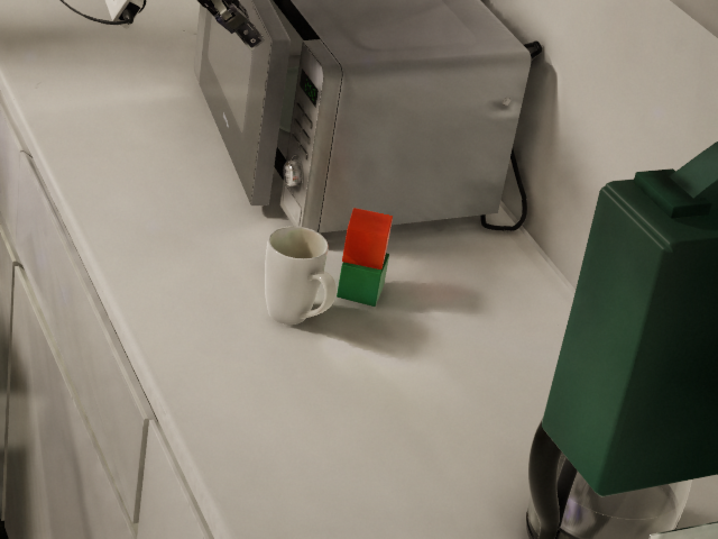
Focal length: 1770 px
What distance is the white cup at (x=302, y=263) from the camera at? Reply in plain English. The white cup at (x=302, y=263) lies at roughly 203 centimeters from the camera.
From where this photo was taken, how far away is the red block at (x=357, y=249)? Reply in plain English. The distance from the camera to the red block at (x=357, y=249) comes out to 212 centimeters.
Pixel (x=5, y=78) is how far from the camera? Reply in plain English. Pixel (x=5, y=78) is at a depth of 249 centimeters.
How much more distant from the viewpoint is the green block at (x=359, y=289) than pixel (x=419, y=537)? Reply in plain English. From the viewpoint, the green block at (x=359, y=289) is farther than pixel (x=419, y=537) by approximately 32 centimeters.
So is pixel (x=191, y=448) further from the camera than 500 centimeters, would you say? Nope
